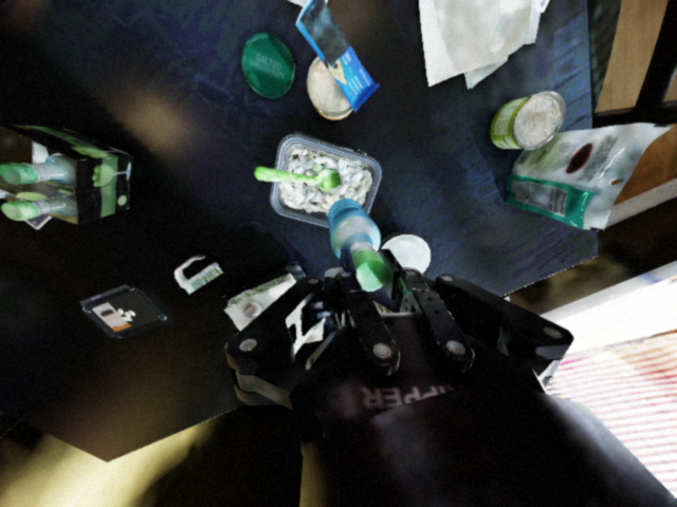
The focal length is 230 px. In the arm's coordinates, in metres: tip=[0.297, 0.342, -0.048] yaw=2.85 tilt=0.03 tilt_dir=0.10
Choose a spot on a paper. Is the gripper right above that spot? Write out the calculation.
Paper: at (455, 49)
Going straight down, the gripper lands at: (361, 253)
Gap right in the image ≈ 0.184 m
Gap up in the image ≈ 0.230 m
Image right, in the arm's axes = (cos(yaw), sin(yaw)) = (cos(2.85), sin(2.85)) = (-0.958, 0.287)
Image up, in the arm's axes = (-sin(yaw), cos(yaw)) = (-0.287, -0.958)
Move = gap right · image right + gap up · image up = 0.184 · (-0.958, 0.287) + 0.230 · (-0.287, -0.958) = (-0.242, -0.168) m
New position = tip + move = (0.297, 0.342) + (-0.242, -0.168) = (0.055, 0.174) m
Distance to move = √((-0.242)² + (-0.168)²) = 0.295 m
Lined up (within 0.02 m)? 0.295 ≥ 0.02, so no
